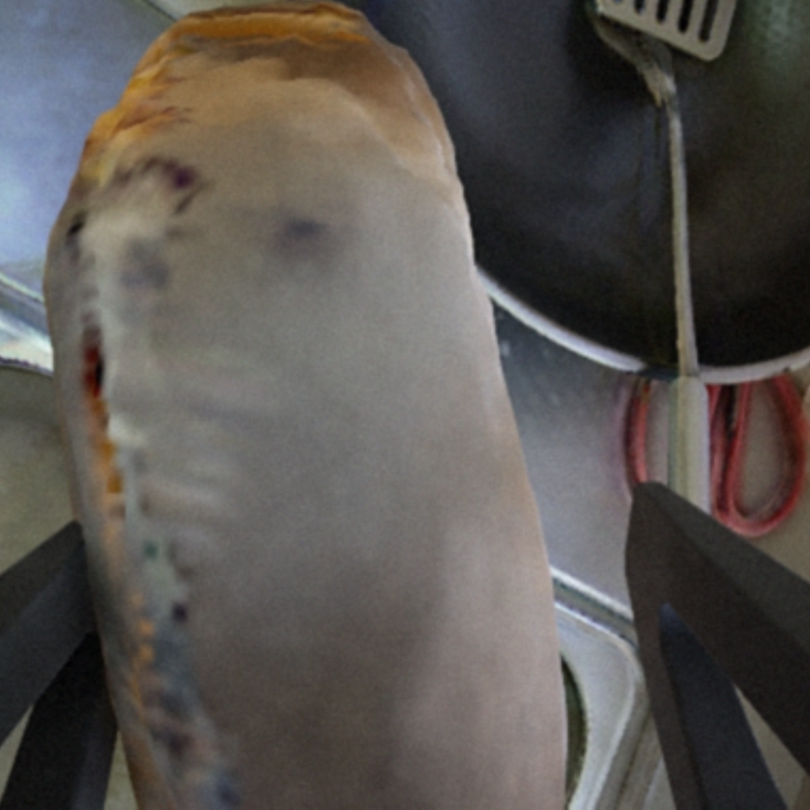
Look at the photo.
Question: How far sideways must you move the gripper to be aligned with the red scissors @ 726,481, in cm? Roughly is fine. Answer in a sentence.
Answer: Relative to the jaws, the side-to-side position of the red scissors @ 726,481 is 17 cm right.

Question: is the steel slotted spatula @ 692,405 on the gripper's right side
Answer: yes

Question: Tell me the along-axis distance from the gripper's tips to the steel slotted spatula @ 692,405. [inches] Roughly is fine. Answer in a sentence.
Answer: The fingertips would draw even with the steel slotted spatula @ 692,405 after a forward move of 7 in.

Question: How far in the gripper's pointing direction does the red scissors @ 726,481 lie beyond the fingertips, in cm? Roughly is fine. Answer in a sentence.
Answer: The red scissors @ 726,481 lies ahead of the gripper tips, along the gripper axis, by 26 cm.

